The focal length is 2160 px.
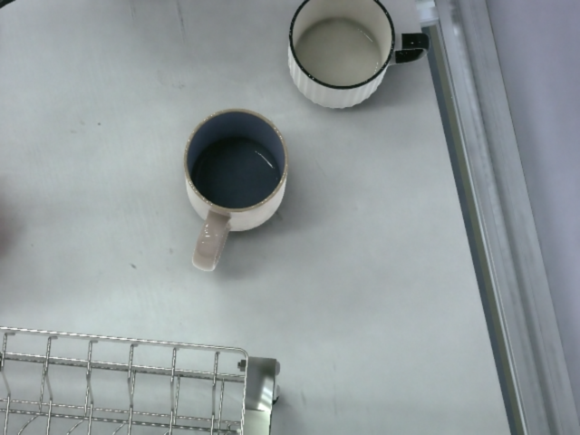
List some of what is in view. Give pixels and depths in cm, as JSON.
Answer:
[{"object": "pale pink mug", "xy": [217, 158], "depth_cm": 189.5}, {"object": "white mug", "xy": [330, 34], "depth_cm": 191.5}, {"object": "silver dish rack", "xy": [253, 408], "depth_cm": 145.3}]

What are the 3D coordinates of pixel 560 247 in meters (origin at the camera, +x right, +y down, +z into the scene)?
(0.234, 0.026, 1.868)

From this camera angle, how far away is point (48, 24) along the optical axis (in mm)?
1918

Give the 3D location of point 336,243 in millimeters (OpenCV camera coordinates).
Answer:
(41, 23, 1895)

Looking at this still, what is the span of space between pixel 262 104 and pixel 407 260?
188 mm

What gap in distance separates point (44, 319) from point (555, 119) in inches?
18.70

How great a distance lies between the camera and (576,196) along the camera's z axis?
175.0cm

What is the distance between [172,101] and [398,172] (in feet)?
0.686

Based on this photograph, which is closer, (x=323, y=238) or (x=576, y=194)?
(x=576, y=194)

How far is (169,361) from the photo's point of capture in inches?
73.82

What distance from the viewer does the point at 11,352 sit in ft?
6.144

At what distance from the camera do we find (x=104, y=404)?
186.8 cm

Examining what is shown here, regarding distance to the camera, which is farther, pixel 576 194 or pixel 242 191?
pixel 242 191

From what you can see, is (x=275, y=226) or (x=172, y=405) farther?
(x=275, y=226)

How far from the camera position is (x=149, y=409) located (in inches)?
73.55

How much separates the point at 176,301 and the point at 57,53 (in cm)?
24.6

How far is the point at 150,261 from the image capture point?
188.8 centimetres

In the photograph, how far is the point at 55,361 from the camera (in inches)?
71.36
